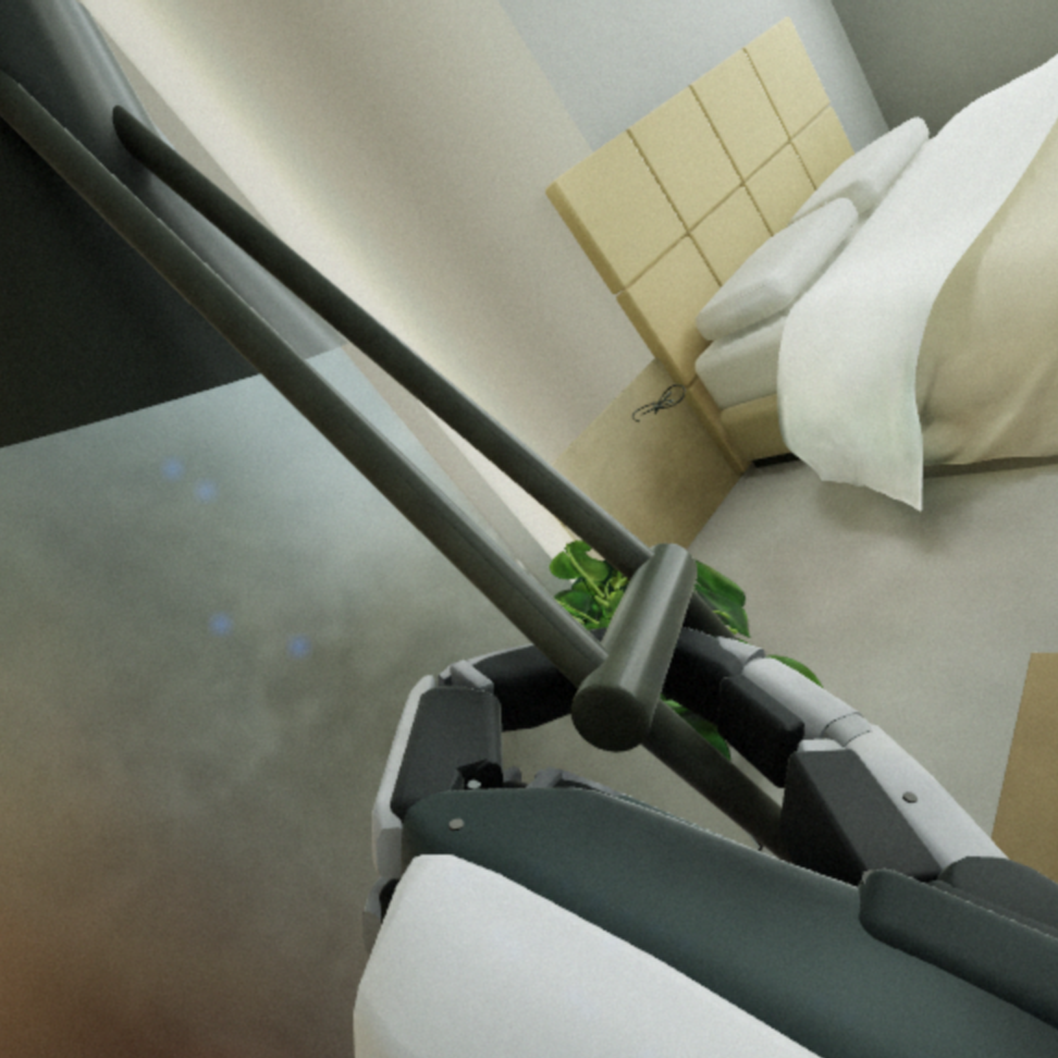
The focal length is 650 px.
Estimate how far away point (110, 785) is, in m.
0.639
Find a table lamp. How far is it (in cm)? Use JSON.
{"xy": [41, 200], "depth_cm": 18.7}
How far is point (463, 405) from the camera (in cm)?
17.6
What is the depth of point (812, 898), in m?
0.084
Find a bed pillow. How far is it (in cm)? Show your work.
Position in the image: (748, 295)
Edges: (710, 340), (850, 200)
Size in the image = sqrt((850 - 710)^2 + (340 - 200)^2) = 198 px
Physical size ≈ 63.9 cm
Depth = focal length * physical size / size in the image = 650 * 63.9 / 198 = 209.8 cm
